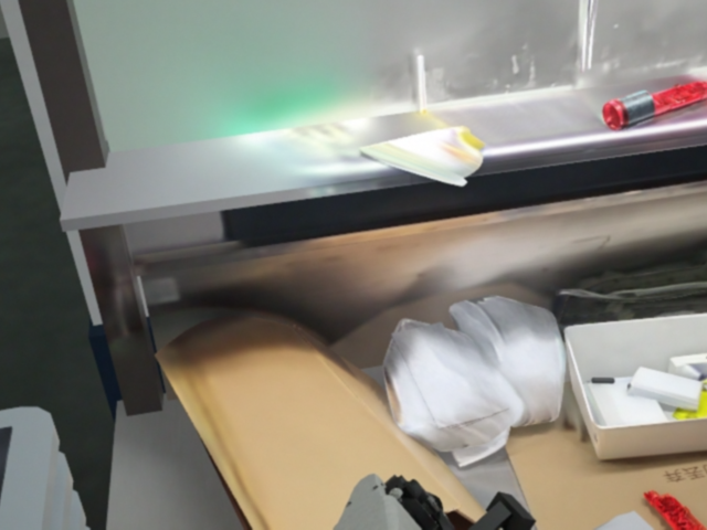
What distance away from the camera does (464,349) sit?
56.33 inches

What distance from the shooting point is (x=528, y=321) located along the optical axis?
146.1 centimetres

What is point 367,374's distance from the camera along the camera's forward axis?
1505 millimetres

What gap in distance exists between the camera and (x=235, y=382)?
1.281 meters

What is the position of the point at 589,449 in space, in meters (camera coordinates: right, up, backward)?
(0.325, -0.255, -1.356)

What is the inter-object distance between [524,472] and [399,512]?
0.547 m

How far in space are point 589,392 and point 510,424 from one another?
15.0 centimetres

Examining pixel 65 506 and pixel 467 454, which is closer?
pixel 65 506

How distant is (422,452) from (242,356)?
27.1cm

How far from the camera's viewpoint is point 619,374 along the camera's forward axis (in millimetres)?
1458

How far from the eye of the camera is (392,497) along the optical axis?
2.785 ft

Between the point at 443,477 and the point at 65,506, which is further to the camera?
the point at 443,477

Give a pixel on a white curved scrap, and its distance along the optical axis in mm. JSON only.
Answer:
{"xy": [422, 152], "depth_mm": 1218}

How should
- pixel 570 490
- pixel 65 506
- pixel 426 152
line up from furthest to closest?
pixel 570 490, pixel 426 152, pixel 65 506

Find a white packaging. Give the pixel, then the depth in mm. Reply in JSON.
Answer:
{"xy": [425, 343], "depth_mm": 1428}

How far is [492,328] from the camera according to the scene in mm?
1461

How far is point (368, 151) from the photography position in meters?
1.232

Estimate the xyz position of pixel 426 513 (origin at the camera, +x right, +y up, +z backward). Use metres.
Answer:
(0.066, -0.223, -0.883)

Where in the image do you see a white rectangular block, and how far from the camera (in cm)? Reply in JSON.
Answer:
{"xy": [686, 395], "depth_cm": 138.7}

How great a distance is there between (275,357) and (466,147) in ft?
1.257
